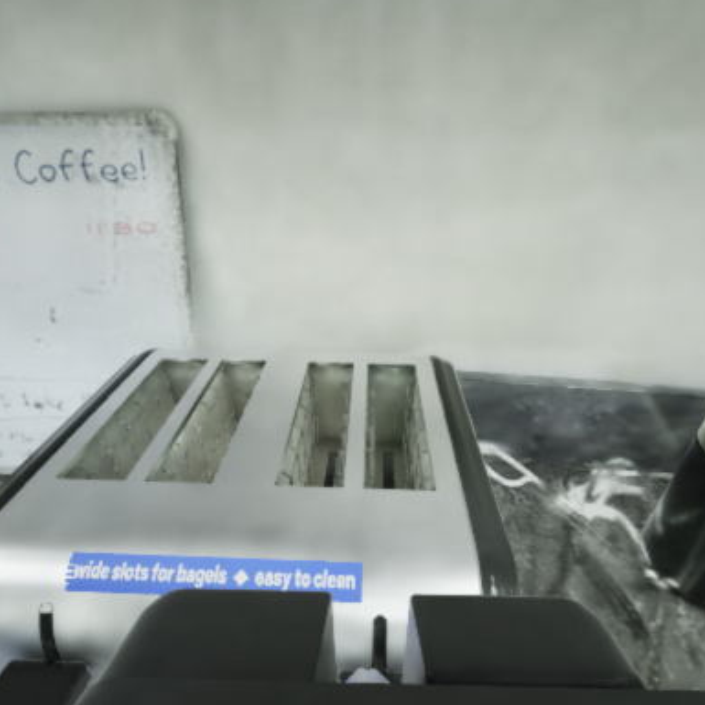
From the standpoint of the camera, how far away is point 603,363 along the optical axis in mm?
443

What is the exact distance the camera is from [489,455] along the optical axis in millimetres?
498

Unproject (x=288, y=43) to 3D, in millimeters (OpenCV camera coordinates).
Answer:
(-49, -245, 355)

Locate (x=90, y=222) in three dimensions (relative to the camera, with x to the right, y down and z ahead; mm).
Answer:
(-243, -118, 411)

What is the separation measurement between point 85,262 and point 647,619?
58.8 centimetres

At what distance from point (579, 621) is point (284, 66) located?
0.42m

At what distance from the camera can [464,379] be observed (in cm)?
45.5

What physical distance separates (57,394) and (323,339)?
28.5 cm

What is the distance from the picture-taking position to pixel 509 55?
33.6 cm

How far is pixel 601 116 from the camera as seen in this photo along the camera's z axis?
344 mm

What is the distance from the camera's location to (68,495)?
0.688ft

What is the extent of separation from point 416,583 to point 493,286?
0.32 meters

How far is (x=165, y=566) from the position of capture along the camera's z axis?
0.18 meters

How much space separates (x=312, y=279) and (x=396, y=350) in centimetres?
12.0

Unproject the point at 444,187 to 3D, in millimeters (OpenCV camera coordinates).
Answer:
(85, -145, 387)

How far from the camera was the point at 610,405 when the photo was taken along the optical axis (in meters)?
0.44

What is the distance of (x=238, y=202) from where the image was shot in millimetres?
421
